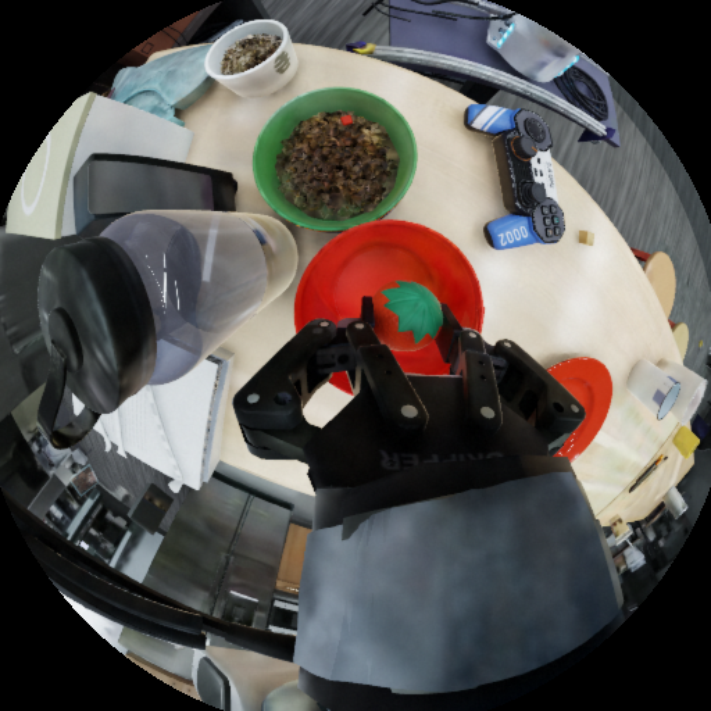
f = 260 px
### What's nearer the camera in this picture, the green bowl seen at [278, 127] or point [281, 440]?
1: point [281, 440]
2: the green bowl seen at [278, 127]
1

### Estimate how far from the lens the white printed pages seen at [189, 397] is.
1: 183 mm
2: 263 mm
2

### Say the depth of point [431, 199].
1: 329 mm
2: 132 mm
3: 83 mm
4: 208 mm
4

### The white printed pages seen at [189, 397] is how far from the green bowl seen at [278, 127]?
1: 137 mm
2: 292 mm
2

